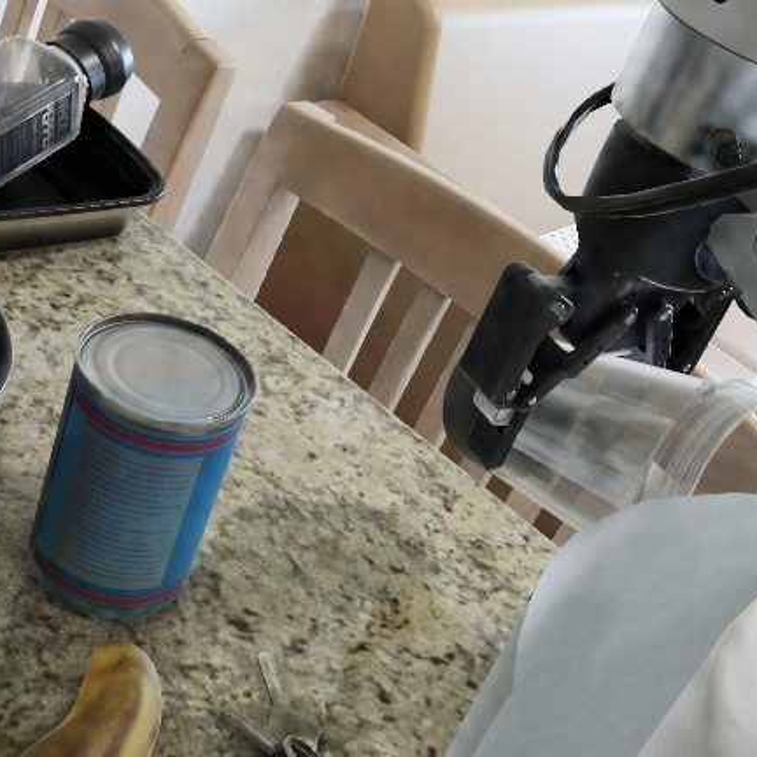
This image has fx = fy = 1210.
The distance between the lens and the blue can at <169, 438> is 47 cm.
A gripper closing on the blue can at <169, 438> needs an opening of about 7 cm.
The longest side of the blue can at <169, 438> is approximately 13 cm.
